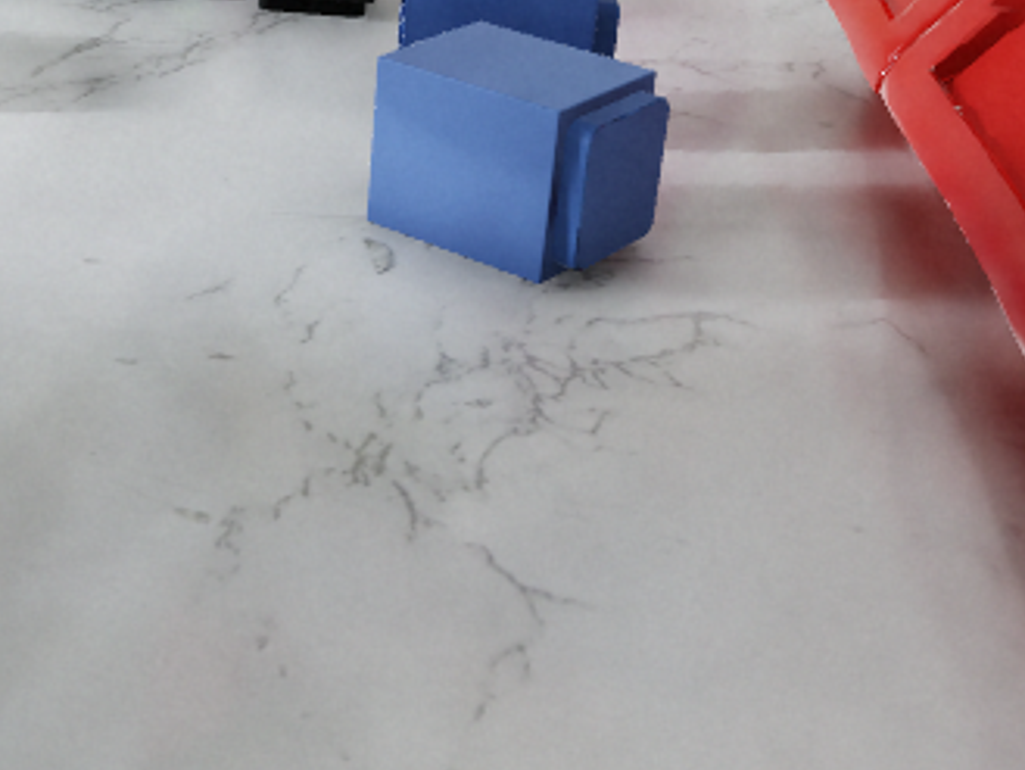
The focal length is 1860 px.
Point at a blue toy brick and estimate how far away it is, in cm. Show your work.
Pixel: (450, 116)
Edge pixels: (373, 114), (656, 193)
Apparent size = sqrt((656 - 373)^2 + (193 - 114)^2) = 294 px
Real size ≈ 5.2 cm
Depth = focal length * real size / apparent size = 1860 * 5.2 / 294 = 32.9 cm
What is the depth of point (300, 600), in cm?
23.2
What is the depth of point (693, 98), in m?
0.412
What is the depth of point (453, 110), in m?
0.319
